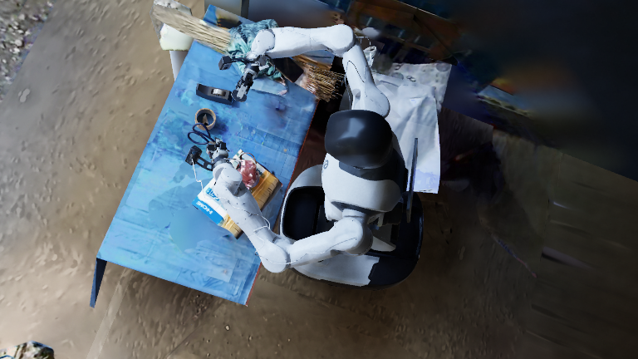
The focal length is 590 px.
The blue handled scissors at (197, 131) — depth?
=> 2.25 m
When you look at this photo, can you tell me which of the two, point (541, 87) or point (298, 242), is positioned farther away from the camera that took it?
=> Point (541, 87)
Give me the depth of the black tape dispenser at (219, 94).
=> 2.49 m
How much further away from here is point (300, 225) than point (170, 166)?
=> 0.63 m
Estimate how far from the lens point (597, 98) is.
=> 3.00 m
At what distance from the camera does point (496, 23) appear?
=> 2.71 m
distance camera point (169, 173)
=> 2.44 m
